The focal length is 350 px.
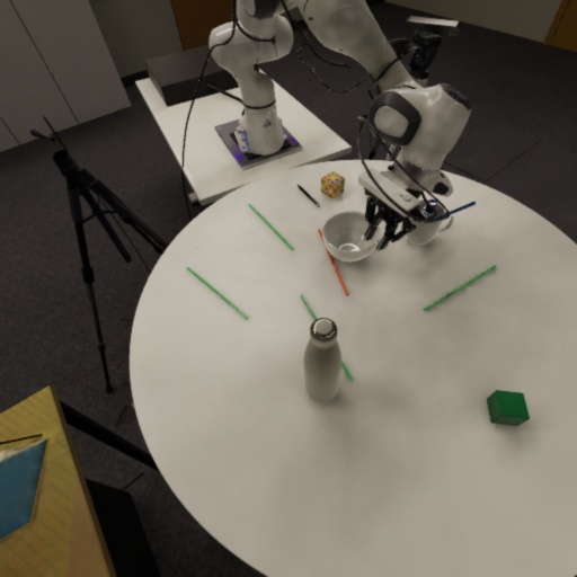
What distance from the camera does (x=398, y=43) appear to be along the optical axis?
1156mm

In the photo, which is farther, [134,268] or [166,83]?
[134,268]

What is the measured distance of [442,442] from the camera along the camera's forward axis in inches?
25.99

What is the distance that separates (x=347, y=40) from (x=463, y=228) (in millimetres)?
594

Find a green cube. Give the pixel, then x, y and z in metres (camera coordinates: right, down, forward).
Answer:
(508,402), at (0.413, 0.215, 0.648)

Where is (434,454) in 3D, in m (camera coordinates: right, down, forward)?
(0.274, 0.312, 0.648)

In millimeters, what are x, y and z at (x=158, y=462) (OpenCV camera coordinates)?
(-252, 337, 670)

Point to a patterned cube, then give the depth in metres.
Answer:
[330,185], 1.078 metres

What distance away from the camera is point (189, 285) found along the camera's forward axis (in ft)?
3.06

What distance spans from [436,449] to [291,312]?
0.42 metres

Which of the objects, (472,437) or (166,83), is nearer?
(472,437)

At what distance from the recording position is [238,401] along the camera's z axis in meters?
0.73

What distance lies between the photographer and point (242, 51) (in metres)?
1.00

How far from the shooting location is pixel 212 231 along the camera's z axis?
105.6 cm

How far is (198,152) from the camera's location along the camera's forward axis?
1337mm

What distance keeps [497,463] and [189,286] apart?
78.4cm

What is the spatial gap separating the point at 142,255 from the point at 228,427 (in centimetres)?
161.1

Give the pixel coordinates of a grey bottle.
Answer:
[314, 363]

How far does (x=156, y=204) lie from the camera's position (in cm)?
233.0
